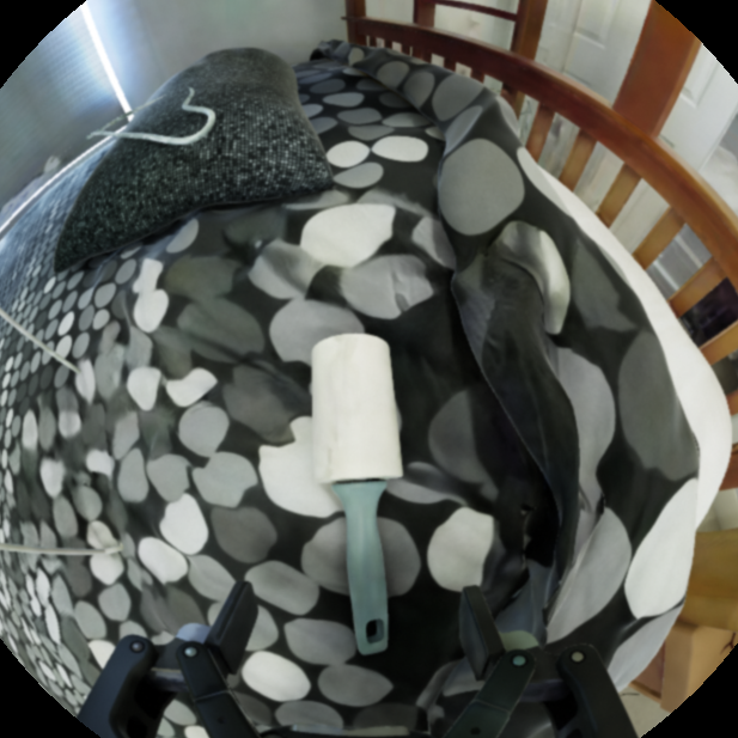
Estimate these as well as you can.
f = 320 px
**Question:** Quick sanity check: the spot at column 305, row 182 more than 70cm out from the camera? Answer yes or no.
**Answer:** No

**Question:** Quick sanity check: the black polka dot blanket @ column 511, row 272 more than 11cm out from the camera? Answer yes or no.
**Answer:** Yes

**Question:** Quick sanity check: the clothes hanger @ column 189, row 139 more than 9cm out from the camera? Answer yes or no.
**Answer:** Yes

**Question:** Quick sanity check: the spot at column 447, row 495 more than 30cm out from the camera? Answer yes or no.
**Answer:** No

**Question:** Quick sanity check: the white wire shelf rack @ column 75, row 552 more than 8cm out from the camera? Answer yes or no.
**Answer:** Yes

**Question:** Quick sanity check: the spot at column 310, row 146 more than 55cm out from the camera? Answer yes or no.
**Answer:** No

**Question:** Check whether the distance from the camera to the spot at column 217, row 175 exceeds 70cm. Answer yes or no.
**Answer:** No

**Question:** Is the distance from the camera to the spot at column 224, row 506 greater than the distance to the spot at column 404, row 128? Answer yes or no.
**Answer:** No

